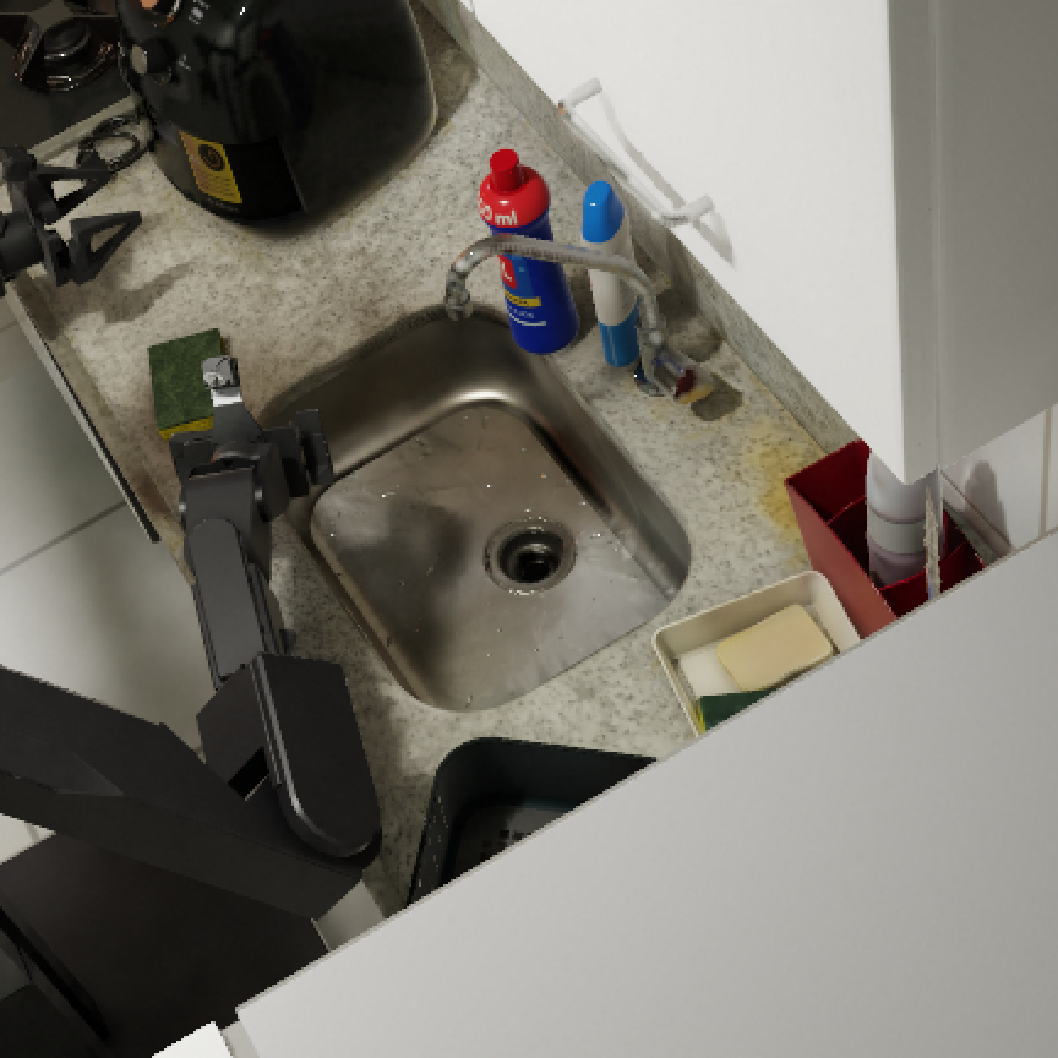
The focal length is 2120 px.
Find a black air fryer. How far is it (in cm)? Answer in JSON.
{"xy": [329, 64], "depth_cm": 205.2}
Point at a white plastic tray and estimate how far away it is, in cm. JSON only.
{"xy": [674, 645], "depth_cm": 178.1}
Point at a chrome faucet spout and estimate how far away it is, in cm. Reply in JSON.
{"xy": [542, 248], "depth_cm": 177.1}
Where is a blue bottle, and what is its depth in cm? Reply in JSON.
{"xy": [522, 280], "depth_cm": 192.9}
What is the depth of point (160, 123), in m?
2.218
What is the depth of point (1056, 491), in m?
1.500
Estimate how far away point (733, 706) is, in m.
1.713
